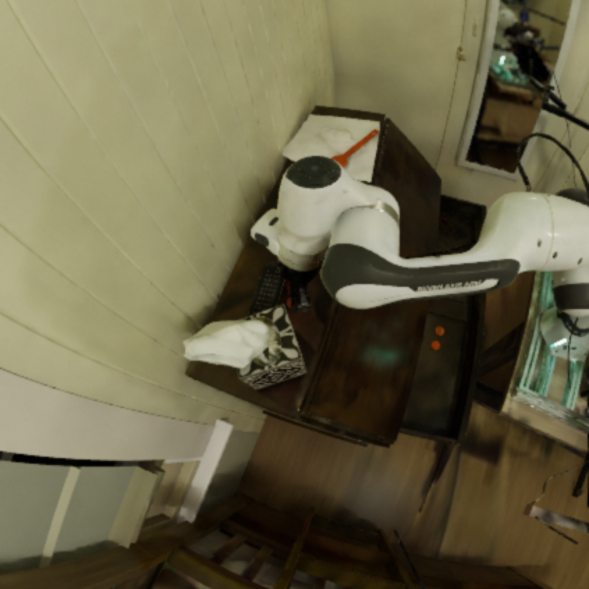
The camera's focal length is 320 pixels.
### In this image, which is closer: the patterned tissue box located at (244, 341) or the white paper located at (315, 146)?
the patterned tissue box

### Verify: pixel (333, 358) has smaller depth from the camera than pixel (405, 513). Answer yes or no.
yes

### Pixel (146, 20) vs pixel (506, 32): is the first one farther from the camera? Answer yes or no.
no

